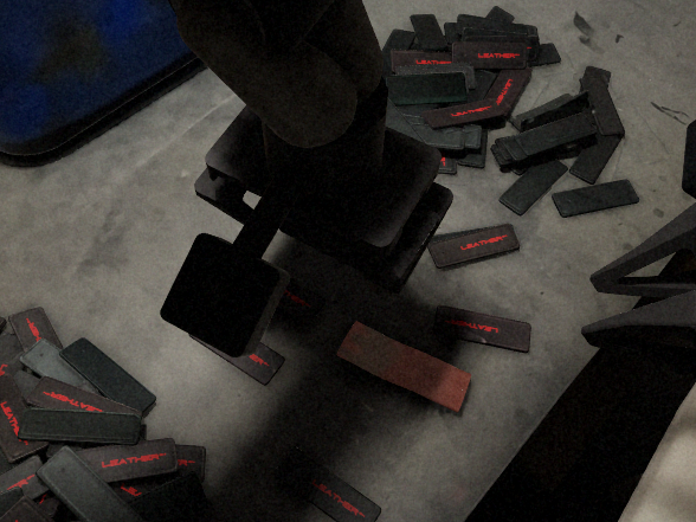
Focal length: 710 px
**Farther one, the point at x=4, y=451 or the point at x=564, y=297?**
When the point at x=4, y=451 and the point at x=564, y=297 are compared by camera distance, the farther is the point at x=564, y=297.

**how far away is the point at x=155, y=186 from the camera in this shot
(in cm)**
The distance from the camera to the point at x=155, y=186 is 53.1 cm.

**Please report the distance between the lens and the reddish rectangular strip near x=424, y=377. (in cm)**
The camera sees the reddish rectangular strip near x=424, y=377 at a depth of 45.8 cm.

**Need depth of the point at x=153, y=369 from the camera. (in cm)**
The camera depth at the point at x=153, y=369 is 45.9 cm.

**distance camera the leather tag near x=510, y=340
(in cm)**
The leather tag near x=510, y=340 appears at a camera distance of 47.7 cm.

